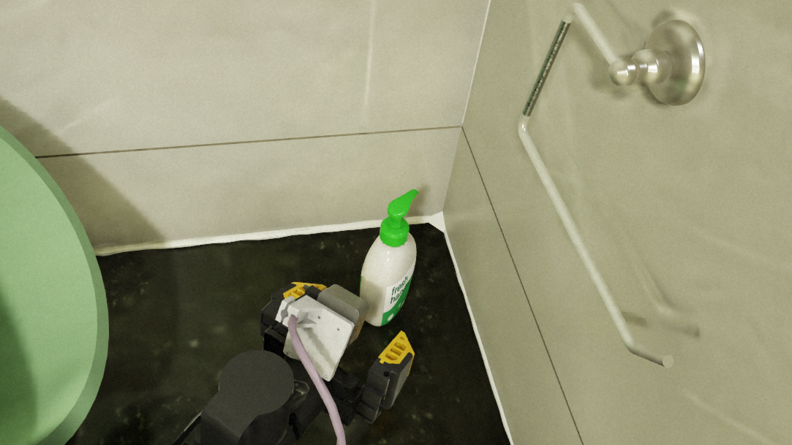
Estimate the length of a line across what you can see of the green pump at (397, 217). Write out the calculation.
True span: about 5.4 cm
Edges: (390, 246), (403, 194)
Span in the image = sqrt((403 - 390)^2 + (246 - 194)^2) = 54 px
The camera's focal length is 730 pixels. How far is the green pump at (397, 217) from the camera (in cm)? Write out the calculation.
Distance from the camera = focal length * true span / span in the image = 730 * 5.4 / 54 = 73.0 cm
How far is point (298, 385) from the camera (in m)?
0.560
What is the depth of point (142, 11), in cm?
63.0
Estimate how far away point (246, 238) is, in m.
0.876
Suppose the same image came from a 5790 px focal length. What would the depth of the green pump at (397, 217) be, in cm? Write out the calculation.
Distance from the camera = focal length * true span / span in the image = 5790 * 5.4 / 54 = 579.0 cm
